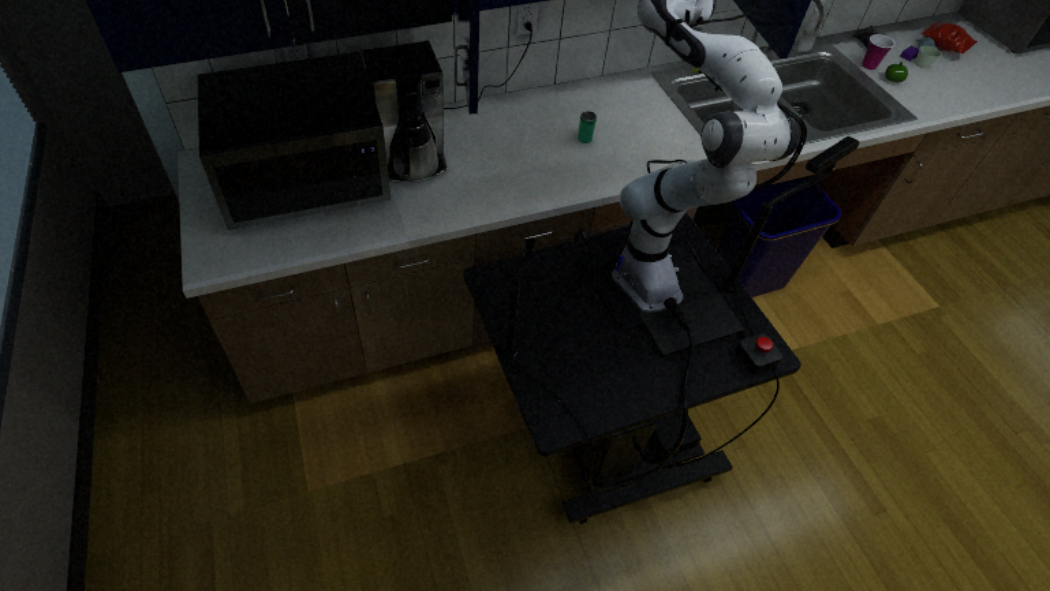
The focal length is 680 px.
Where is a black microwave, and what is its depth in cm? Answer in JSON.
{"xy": [333, 150], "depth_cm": 196.9}
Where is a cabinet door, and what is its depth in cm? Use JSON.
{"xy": [919, 205], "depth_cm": 302.3}
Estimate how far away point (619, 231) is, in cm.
214.5
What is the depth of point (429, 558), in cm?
228.8
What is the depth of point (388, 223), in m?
2.149
